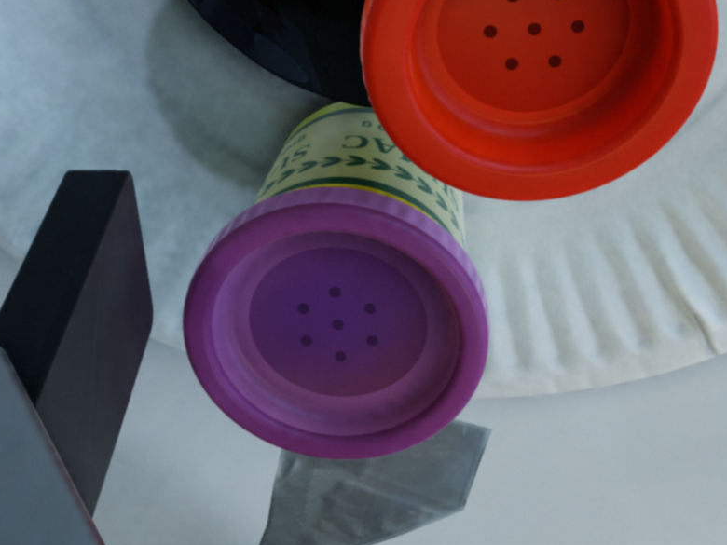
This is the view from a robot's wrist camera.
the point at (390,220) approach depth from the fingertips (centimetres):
4.1
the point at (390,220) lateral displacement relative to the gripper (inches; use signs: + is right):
-0.6
